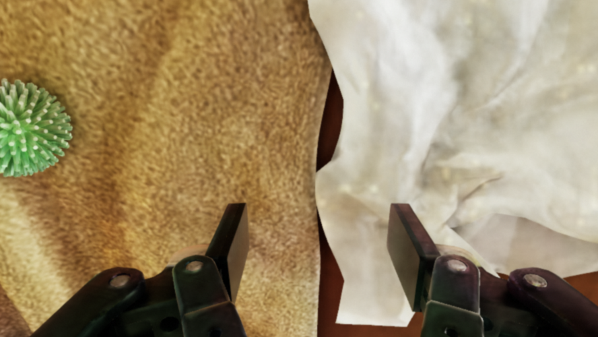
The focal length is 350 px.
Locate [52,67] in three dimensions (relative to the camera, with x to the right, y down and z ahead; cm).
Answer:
(-10.2, -4.2, 14.6)

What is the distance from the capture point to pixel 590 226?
0.141 meters

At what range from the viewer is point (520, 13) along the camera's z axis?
0.429 ft

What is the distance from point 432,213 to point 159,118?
0.132 m

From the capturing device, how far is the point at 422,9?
5.14 inches

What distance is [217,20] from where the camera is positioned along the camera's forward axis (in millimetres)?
135

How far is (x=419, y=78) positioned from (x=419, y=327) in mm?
173

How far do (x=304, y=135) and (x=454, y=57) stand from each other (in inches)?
2.79

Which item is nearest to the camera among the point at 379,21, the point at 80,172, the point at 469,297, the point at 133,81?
the point at 469,297

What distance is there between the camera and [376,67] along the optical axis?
13.0 cm

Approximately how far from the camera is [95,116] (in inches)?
6.17

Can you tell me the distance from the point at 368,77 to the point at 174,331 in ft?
0.349

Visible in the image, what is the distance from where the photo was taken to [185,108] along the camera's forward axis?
0.492ft

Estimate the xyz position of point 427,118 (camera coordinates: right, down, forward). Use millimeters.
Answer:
(51, -20, 138)

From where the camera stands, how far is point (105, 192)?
0.568 ft

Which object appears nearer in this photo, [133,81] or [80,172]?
[133,81]

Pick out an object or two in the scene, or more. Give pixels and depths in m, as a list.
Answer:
- green spiky ball (1,119): 0.132 m

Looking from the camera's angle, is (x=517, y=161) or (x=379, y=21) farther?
(x=517, y=161)
